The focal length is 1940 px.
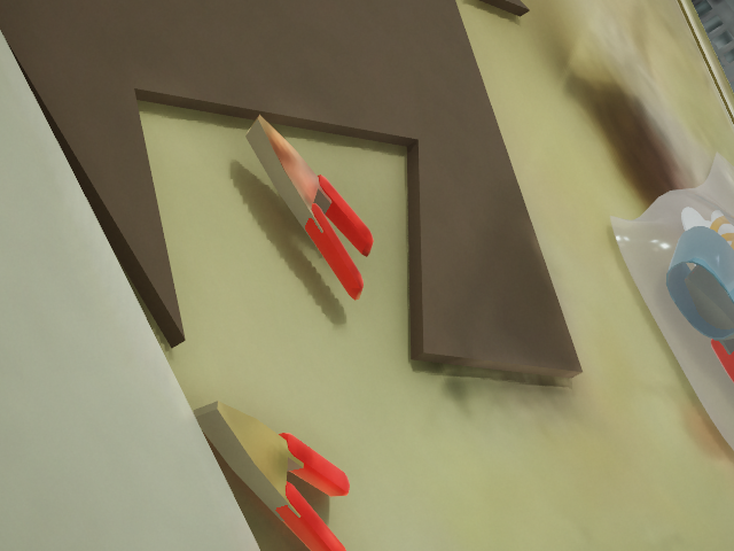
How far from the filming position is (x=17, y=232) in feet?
0.845

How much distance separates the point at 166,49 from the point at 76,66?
0.025 metres

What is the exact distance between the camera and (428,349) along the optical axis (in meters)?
0.340

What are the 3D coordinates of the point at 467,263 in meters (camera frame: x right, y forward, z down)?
(0.019, 0.365, -0.002)

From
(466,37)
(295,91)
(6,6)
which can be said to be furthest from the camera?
(466,37)

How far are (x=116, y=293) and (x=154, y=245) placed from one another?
0.80 inches

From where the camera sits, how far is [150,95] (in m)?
0.311

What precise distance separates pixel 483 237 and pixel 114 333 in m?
0.123

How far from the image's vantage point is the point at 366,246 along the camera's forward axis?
0.334 metres

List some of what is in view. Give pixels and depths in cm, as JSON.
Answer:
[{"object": "clear kit bag", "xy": [715, 279], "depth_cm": 42.5}]

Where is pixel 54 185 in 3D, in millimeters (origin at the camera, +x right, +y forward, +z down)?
(-44, 272, -13)

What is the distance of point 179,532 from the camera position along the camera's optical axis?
0.256m

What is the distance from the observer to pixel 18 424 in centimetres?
23.9

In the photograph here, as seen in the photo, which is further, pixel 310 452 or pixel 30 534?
pixel 310 452

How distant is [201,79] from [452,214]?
67 millimetres

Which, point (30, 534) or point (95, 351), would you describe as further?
point (95, 351)

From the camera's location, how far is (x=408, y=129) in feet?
1.216

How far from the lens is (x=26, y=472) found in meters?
0.236
